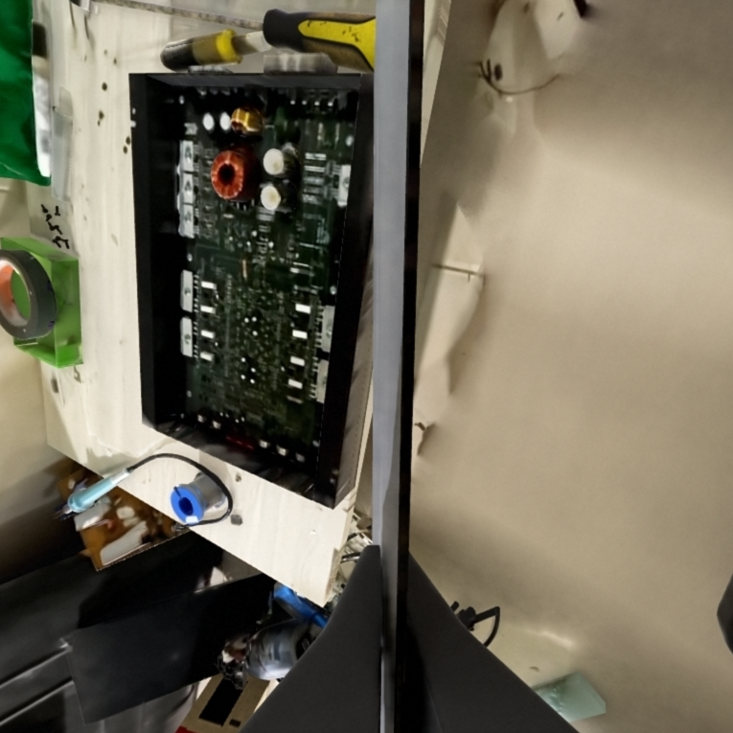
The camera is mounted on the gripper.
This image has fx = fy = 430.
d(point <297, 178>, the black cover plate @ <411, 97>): 34.4cm
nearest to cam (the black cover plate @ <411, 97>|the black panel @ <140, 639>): the black cover plate
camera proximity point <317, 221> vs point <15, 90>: point <317, 221>
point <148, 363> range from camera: 44.0cm
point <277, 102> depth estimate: 33.6cm
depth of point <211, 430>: 46.1cm
